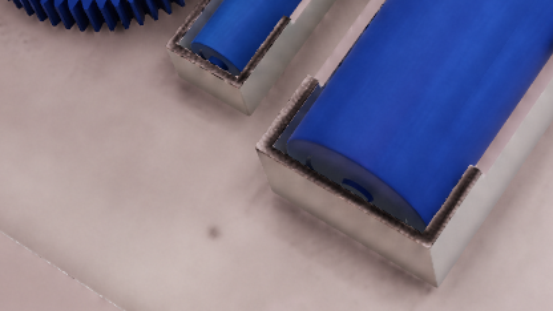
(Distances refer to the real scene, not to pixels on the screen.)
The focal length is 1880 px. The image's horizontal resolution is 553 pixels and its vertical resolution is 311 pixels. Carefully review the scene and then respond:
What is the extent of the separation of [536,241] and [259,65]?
6.5cm

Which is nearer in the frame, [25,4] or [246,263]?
[246,263]

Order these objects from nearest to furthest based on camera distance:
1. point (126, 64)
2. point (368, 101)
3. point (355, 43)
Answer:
point (368, 101) → point (355, 43) → point (126, 64)

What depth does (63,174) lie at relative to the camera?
384 millimetres

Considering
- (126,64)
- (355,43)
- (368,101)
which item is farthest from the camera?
(126,64)

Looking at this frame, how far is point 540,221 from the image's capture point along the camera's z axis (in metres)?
0.364

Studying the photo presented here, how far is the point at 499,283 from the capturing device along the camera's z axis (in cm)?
36.0

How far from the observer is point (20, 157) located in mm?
387

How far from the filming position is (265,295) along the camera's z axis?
36.6 centimetres

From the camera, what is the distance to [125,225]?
377 mm

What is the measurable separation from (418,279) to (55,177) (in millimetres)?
78

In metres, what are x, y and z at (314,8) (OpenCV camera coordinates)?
(0.008, -0.030, 0.384)

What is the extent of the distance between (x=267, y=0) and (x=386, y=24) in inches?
1.33

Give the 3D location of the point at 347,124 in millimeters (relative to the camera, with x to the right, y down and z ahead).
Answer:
(13, -6, 343)

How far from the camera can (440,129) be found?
1.128 feet

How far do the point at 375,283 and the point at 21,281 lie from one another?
0.068m

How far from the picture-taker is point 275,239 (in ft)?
1.217

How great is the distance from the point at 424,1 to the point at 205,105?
57 millimetres

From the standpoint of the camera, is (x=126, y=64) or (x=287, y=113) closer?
(x=287, y=113)

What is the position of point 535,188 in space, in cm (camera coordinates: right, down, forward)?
(5.0, 0.6, 36.7)

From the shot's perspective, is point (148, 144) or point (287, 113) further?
point (148, 144)

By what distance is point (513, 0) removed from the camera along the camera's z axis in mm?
351

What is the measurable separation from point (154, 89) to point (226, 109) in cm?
1.6
